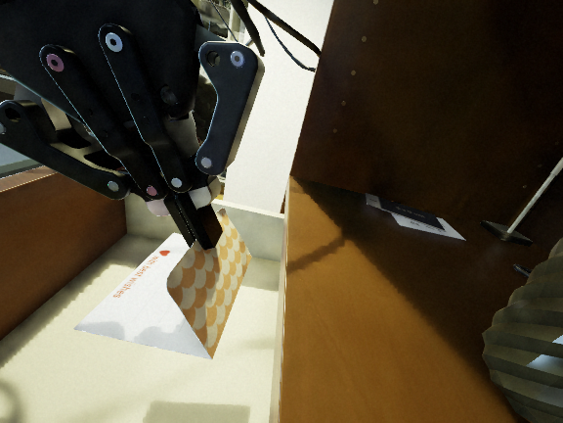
> Please tell me the depth of the greeting card at 175,294 as seen from the camera. In mm, please. Leave out the unit.
115
> If you stretched a string from the white paper at 452,231 straight to the greeting card at 175,294, how long would it be, in mm? Leave out the unit.
299
> Using depth, how far is pixel 357,162 from the dark card at 377,201, in mm? Leave out the unit.
58
> Which is at less depth: pixel 301,224 or pixel 357,162?
pixel 301,224
